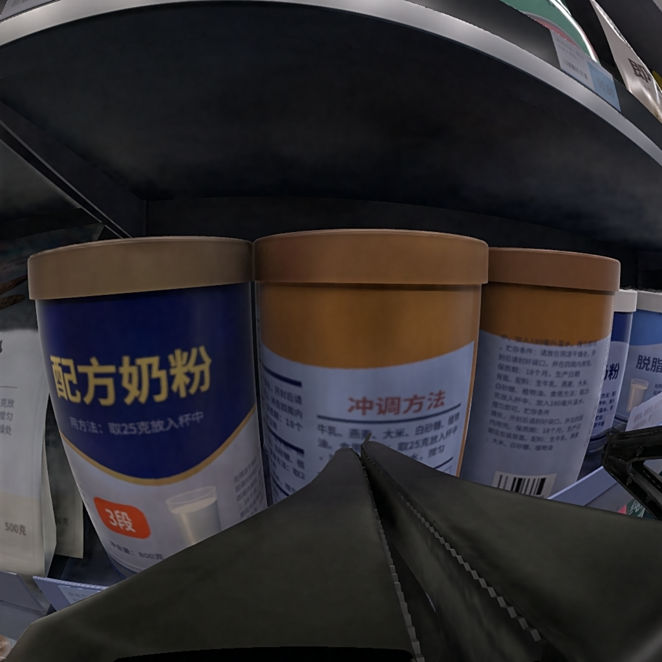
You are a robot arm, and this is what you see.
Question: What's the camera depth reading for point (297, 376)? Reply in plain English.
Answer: The depth of point (297, 376) is 14.9 centimetres.

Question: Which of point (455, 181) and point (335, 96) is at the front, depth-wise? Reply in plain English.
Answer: Comparing point (455, 181) with point (335, 96), the nearer to the camera is point (335, 96).

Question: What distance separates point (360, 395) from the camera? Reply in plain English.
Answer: Relative to the camera, point (360, 395) sits at a depth of 13.9 centimetres.

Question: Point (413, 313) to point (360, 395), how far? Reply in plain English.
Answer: The real-world distance between point (413, 313) and point (360, 395) is approximately 4.0 centimetres.

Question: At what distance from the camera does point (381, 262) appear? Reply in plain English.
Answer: The depth at point (381, 262) is 12.5 centimetres.

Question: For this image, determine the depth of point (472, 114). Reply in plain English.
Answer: In camera coordinates, point (472, 114) has a depth of 16.2 centimetres.

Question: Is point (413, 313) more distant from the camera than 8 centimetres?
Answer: yes

